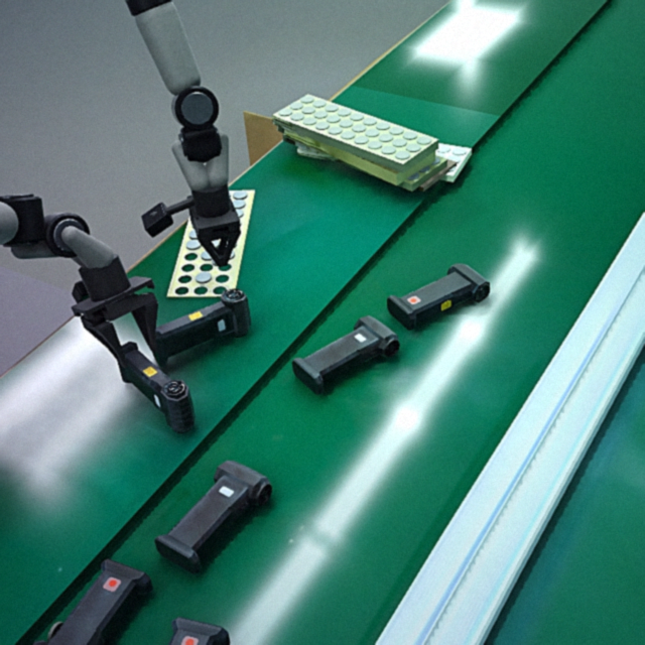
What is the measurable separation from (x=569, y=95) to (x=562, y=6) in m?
0.432

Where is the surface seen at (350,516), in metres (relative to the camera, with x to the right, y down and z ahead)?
(0.035, 0.244, 1.234)

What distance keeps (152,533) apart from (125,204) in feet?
6.870

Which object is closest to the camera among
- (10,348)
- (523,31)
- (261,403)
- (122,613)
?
(122,613)

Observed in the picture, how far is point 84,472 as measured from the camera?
130.0 cm

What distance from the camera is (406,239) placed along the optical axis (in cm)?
169.4

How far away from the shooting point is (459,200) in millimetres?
1779

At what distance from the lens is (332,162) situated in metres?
1.877

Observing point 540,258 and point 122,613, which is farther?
point 540,258

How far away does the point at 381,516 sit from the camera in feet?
4.038

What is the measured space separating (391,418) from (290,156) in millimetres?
727

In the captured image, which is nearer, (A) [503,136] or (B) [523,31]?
(A) [503,136]

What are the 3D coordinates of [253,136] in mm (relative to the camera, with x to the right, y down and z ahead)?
(-172, -462, 2440)

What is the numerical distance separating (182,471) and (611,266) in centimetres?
75.3

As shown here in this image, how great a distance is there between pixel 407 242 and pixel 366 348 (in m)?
0.319

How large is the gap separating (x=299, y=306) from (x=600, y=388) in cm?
47.2

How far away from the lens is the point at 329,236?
1686 millimetres

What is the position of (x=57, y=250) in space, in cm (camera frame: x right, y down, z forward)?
(-33.9, -9.2, 125.8)

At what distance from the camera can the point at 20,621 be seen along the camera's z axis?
1126mm

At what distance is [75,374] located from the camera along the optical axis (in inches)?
57.20

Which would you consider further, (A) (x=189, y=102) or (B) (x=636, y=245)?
(B) (x=636, y=245)

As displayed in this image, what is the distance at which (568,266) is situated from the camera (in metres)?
1.603

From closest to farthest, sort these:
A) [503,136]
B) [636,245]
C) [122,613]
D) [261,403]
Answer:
[122,613], [261,403], [636,245], [503,136]
